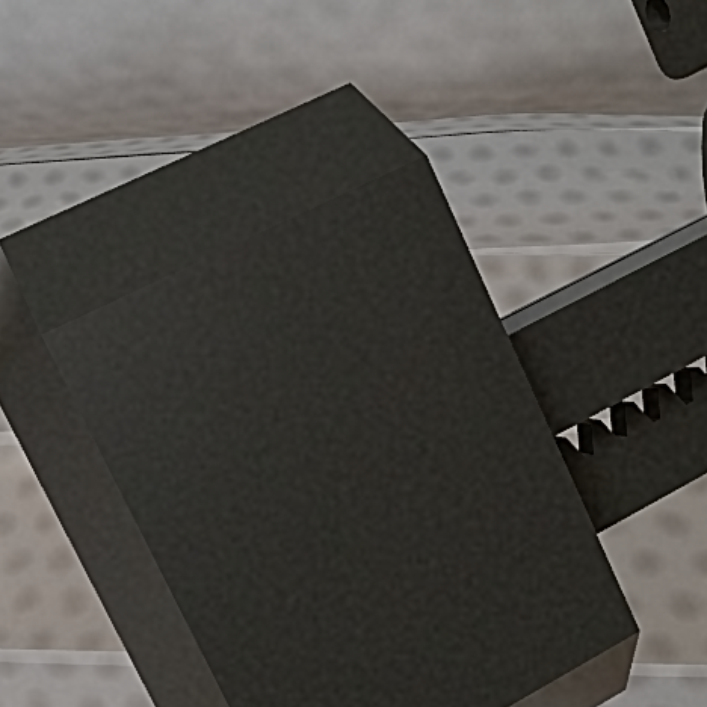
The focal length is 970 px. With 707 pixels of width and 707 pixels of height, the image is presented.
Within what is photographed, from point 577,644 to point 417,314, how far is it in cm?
3.1

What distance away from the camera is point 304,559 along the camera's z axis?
76mm

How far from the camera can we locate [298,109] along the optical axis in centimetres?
8.5

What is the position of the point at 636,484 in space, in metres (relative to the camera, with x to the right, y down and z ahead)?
(0.028, 0.013, 0.097)

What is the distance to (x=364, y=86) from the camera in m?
0.226

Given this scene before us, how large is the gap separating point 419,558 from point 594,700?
0.085ft

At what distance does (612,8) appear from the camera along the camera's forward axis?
0.669ft

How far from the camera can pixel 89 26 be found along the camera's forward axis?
21.1 centimetres

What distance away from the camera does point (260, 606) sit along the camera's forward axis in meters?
0.075

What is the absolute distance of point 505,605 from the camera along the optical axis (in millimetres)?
80

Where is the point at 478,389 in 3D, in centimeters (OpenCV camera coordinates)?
(1.0, 0.3, 8.0)

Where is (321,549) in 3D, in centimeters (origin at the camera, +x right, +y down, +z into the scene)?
(-0.3, 1.6, 7.6)

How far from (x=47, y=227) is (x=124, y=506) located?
0.080ft

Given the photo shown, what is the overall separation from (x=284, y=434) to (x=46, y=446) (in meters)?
0.019

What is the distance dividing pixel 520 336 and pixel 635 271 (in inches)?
0.49

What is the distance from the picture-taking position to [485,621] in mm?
79

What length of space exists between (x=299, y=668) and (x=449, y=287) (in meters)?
0.033

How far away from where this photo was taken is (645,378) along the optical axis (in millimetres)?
90
